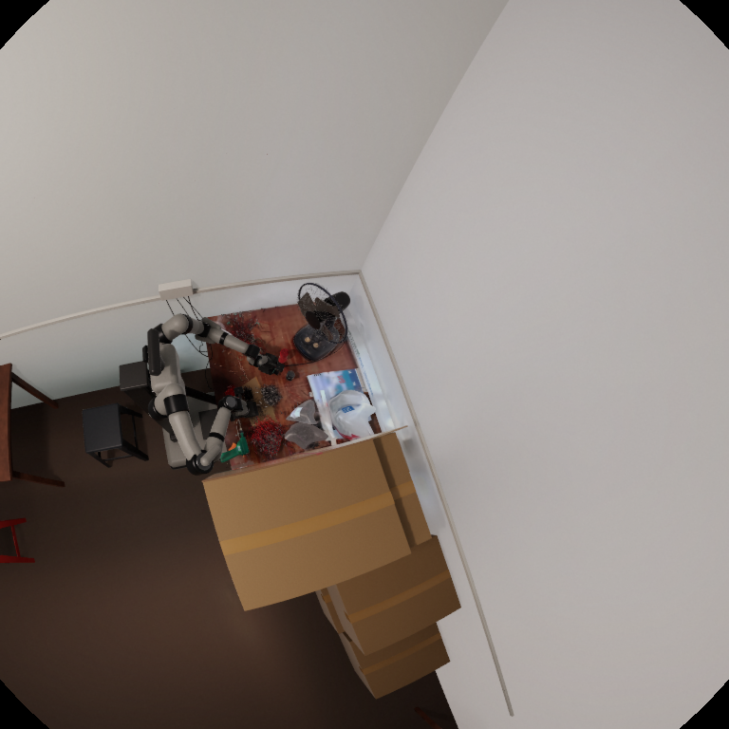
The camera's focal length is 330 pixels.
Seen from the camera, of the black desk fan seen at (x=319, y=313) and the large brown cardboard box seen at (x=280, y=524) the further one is the black desk fan.
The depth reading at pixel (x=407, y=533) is 123 cm.
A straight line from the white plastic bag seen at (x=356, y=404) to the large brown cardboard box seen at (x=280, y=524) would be 83 cm long.
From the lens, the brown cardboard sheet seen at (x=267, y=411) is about 170 cm away.
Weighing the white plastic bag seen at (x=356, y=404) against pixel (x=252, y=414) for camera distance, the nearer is pixel (x=252, y=414).
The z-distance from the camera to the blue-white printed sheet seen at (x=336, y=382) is 189 cm.
